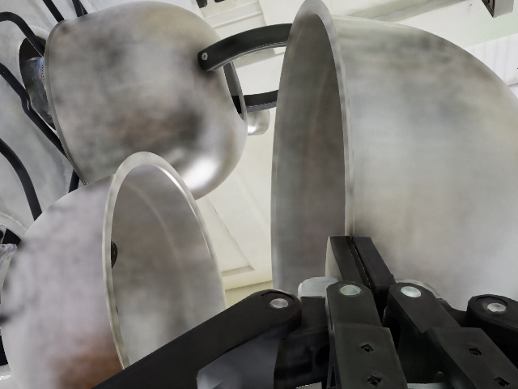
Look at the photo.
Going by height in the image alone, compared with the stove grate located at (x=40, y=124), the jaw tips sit lower.
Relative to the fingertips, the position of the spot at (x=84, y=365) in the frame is lower.
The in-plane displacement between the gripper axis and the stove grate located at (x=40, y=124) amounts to 0.196 metres left and 0.013 metres up.
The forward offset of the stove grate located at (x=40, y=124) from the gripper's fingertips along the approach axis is 0.221 metres.
